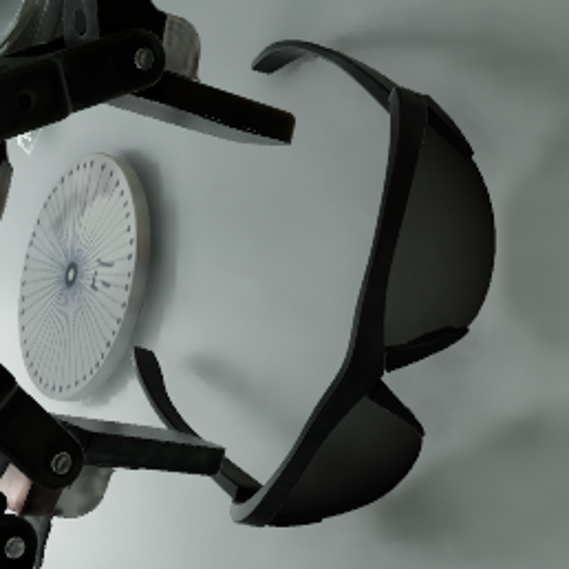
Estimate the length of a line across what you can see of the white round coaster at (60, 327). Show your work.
Actual size ≈ 10.2 cm
Edges: (59, 400), (108, 154)
Size in the image = sqrt((108 - 59)^2 + (400 - 154)^2) = 251 px
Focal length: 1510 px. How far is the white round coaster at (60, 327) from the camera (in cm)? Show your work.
Depth = focal length * actual size / size in the image = 1510 * 10.2 / 251 = 61.4 cm
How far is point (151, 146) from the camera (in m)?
0.597
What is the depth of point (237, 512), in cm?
44.5
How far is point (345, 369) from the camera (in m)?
0.398
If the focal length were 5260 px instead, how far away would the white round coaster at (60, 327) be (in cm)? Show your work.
Depth = focal length * actual size / size in the image = 5260 * 10.2 / 251 = 213.8 cm
